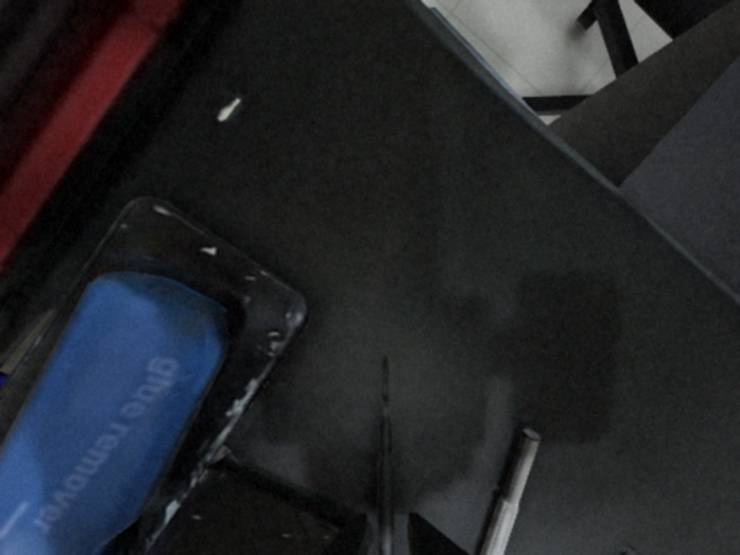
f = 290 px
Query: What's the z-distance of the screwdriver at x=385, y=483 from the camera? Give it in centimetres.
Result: 12.1 centimetres
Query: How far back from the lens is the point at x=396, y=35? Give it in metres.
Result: 0.106 metres
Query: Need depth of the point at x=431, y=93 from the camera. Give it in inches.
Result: 4.3 inches
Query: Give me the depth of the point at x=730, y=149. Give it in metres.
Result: 0.112 metres
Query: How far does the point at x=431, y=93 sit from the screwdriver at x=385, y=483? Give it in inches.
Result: 6.1 inches
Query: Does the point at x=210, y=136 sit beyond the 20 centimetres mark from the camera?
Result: No
